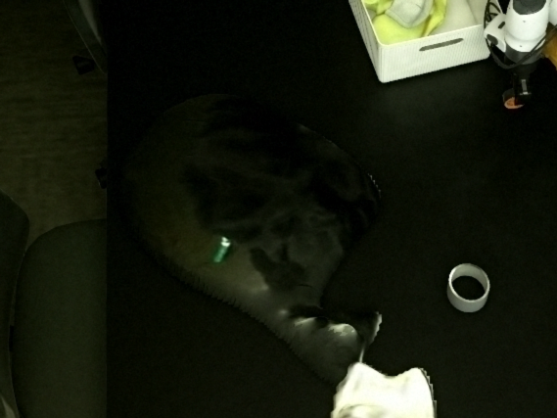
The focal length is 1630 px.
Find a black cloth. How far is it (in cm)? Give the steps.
Position in the image: (245, 233)
Endpoints: (216, 298), (327, 140)
Size in the image = √((327 − 216)² + (298 − 140)²) = 193 px
Real size ≈ 43.7 cm
Depth = focal length × real size ÷ size in the image = 1630 × 43.7 ÷ 193 = 369.1 cm
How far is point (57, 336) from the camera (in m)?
3.55
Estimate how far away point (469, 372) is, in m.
3.35
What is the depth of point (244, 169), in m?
3.52
